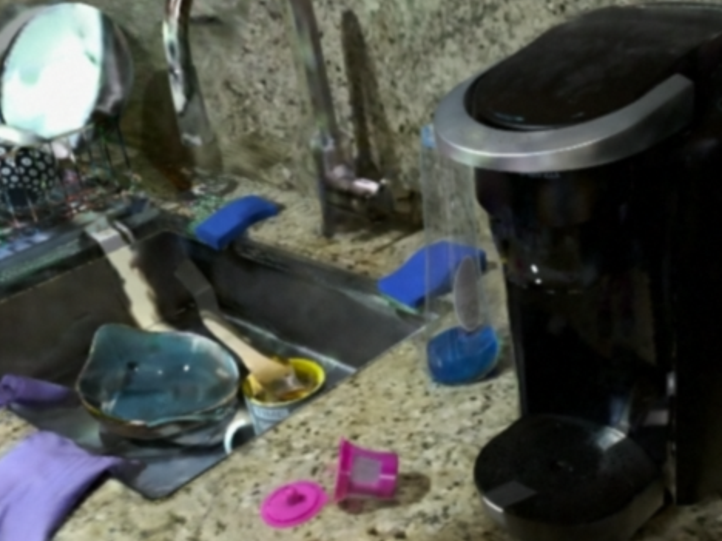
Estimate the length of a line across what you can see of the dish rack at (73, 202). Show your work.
Real size: about 13.2 cm
Edges: (9, 151), (46, 252)
Size in the image = sqrt((46 - 9)^2 + (252 - 151)^2) = 108 px
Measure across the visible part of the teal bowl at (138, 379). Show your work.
Real size: about 18.6 cm
Edges: (79, 374), (235, 395)
Size in the image = sqrt((235 - 79)^2 + (395 - 374)^2) = 157 px
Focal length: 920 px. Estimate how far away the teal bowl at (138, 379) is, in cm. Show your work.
Distance from the camera = focal length * real size / size in the image = 920 * 18.6 / 157 = 109.0 cm
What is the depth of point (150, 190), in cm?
132.6
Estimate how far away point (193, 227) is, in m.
1.193
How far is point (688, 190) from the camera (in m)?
0.510
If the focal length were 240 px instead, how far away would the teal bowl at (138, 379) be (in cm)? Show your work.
Distance from the camera = focal length * real size / size in the image = 240 * 18.6 / 157 = 28.4 cm
